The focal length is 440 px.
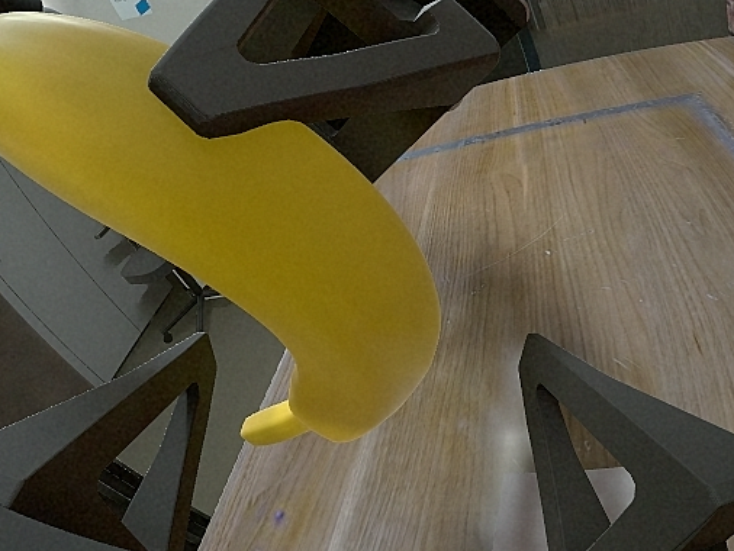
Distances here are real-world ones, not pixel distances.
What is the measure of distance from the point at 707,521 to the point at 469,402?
244 mm

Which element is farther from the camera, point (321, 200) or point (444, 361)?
point (444, 361)

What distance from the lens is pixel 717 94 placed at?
15.32 inches

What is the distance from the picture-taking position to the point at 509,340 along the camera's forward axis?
0.993ft

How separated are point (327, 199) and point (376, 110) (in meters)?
0.03

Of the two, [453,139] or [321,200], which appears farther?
[453,139]

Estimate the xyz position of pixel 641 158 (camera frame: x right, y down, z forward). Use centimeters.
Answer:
(28.4, -11.6, 37.6)

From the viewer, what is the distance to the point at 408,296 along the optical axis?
0.09 metres

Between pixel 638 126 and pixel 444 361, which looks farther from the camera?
pixel 638 126

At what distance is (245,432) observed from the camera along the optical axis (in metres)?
0.16

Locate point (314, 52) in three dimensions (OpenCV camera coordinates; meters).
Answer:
(-0.019, -0.080, 0.141)

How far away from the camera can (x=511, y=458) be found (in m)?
0.24

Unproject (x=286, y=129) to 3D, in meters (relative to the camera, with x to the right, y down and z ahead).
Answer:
(-0.013, -0.024, 0.067)

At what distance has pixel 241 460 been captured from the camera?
320 mm

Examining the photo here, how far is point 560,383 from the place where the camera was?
3.65 inches

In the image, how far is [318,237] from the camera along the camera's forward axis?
7.0cm

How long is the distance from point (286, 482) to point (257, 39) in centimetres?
28.2

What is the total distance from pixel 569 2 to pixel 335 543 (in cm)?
189.0

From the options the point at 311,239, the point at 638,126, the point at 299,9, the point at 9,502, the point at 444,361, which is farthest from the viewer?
the point at 638,126

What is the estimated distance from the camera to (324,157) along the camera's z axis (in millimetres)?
71

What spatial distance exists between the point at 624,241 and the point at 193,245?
34.7 cm

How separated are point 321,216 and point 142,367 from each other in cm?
5.6

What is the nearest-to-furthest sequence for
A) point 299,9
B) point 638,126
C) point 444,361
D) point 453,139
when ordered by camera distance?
point 299,9
point 444,361
point 638,126
point 453,139
